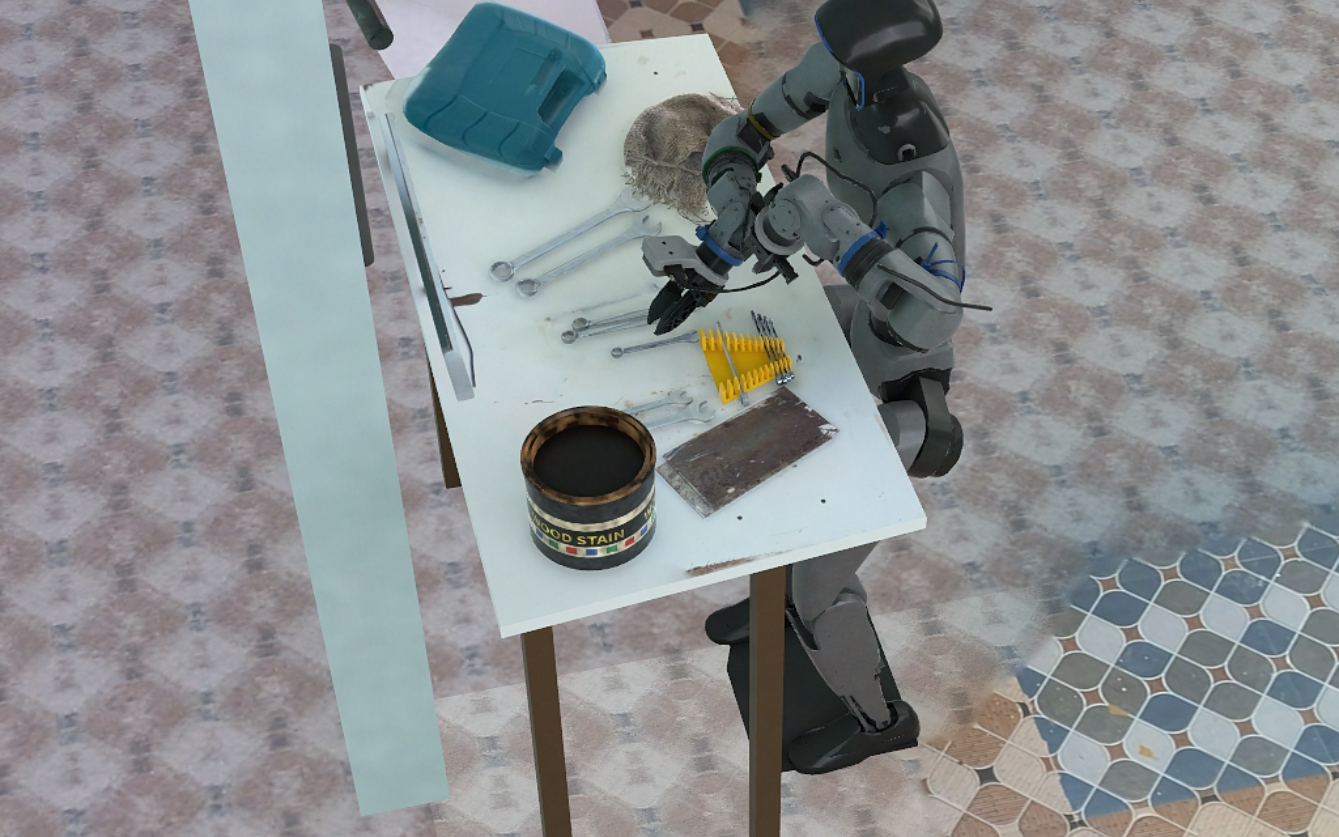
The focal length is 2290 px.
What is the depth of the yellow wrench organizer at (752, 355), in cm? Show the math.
Actual size ≈ 10.0 cm
Edges: (708, 368), (783, 340)
Apparent size = √((783 - 708)² + (368 - 340)²) = 80 px
Distance from the camera = focal length · actual size / apparent size = 2290 · 10.0 / 80 = 286.2 cm
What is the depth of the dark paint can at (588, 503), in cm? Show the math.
Actual size ≈ 19.0 cm
Edges: (588, 405), (588, 570)
Apparent size = 570 - 405 = 165 px
Distance from the camera = focal length · actual size / apparent size = 2290 · 19.0 / 165 = 263.7 cm
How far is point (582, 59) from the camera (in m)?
3.222
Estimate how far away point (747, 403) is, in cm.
280.2
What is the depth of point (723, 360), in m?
2.869
